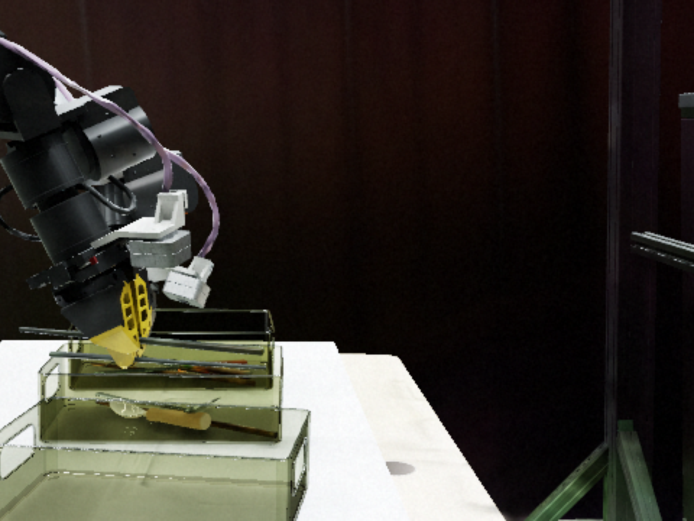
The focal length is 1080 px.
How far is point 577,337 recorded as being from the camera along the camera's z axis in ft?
8.649

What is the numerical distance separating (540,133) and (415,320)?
1.755 feet

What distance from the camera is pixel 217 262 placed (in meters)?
2.515

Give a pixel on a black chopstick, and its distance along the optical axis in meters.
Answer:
[214, 346], 0.941 meters

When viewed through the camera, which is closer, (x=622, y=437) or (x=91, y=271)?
(x=91, y=271)

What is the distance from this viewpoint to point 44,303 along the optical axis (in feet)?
8.493

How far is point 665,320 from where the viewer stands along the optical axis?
8.541 ft

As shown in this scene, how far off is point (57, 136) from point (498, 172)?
172.0 centimetres

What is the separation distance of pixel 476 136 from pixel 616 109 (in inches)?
15.82

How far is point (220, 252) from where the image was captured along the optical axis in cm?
251.7

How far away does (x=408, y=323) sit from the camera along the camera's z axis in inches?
101.28

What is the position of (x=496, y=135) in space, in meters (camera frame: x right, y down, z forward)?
(0.351, -0.294, 2.529)

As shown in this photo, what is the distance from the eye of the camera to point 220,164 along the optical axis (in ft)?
8.211

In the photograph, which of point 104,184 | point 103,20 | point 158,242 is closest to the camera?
point 158,242

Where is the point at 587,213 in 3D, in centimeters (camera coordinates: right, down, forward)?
(58.4, -11.4, 260.9)

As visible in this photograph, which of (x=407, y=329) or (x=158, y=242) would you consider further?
(x=407, y=329)

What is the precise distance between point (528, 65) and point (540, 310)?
1.932 ft

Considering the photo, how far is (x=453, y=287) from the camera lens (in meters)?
2.573
